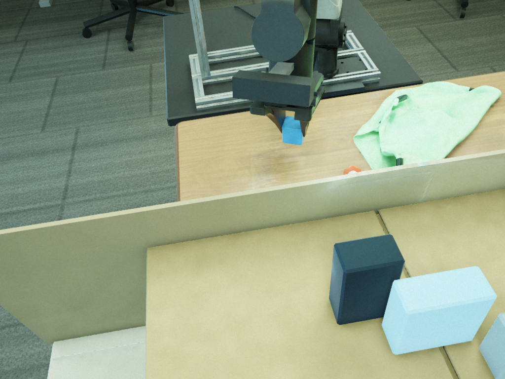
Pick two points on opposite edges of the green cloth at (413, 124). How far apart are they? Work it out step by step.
Actual size ~ 21.4 cm
Endpoints: (356, 133), (485, 113)
Size in pixels = sqrt((485 - 356)**2 + (133 - 113)**2) = 131 px
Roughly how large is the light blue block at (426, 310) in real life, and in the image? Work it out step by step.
Actual size ~ 8.9 cm
Endpoints: (382, 319), (495, 298)
Size in pixels = sqrt((495 - 382)**2 + (319 - 298)**2) = 115 px
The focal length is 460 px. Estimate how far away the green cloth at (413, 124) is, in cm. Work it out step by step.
Distance from the camera = focal length * actual size / size in pixels = 460 * 21.4 / 131 = 75.1 cm
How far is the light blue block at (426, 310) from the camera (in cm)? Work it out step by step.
Distance from the camera = focal length * actual size / size in pixels = 460 * 8.9 / 115 = 35.6 cm
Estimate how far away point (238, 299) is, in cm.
42.9
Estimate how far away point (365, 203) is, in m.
0.48
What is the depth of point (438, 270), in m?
0.44
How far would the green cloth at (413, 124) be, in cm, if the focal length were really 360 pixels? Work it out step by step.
Distance from the camera = focal length * actual size / size in pixels = 360 * 21.4 / 131 = 58.8 cm
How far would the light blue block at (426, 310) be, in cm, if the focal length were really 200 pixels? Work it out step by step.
Distance from the camera = focal length * actual size / size in pixels = 200 * 8.9 / 115 = 15.5 cm
